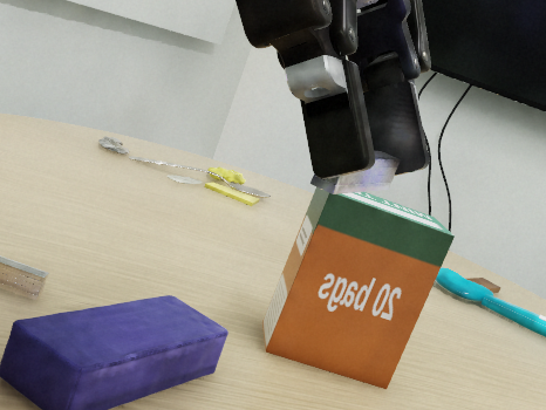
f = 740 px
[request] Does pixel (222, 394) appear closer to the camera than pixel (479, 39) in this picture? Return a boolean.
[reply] true
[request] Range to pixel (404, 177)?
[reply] 2.07 m
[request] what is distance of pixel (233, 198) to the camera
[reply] 0.92 m
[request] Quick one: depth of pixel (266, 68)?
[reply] 2.15 m
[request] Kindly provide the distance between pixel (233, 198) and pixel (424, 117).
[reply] 1.23 m
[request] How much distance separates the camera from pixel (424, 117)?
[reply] 2.04 m
